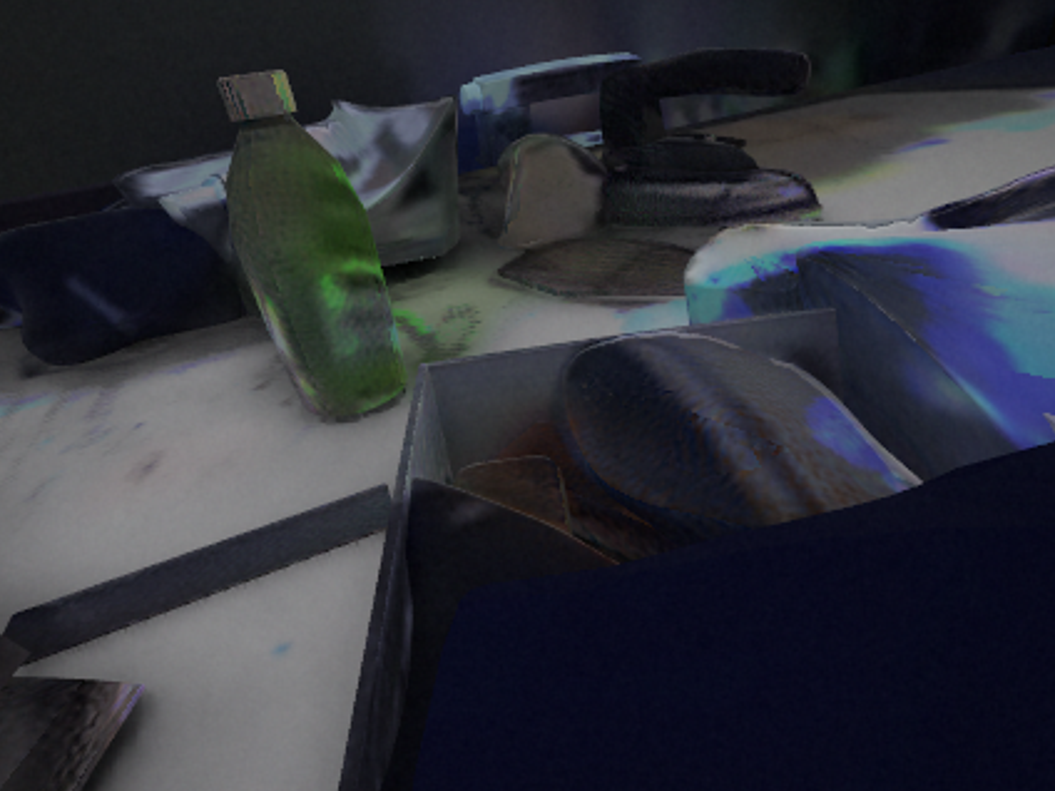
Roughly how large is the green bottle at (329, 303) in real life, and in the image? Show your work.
Physical size ≈ 15.3 cm
Endpoints: (256, 119), (371, 407)
Apparent size = √((371 − 256)² + (407 − 119)²) = 310 px
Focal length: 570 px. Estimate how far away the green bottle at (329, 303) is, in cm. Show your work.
Depth = focal length × physical size ÷ apparent size = 570 × 15.3 ÷ 310 = 28.1 cm
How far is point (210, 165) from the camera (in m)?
0.566
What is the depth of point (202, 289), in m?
0.474
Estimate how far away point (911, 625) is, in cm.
6.9
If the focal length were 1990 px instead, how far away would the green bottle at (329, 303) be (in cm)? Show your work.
Depth = focal length × physical size ÷ apparent size = 1990 × 15.3 ÷ 310 = 98.2 cm
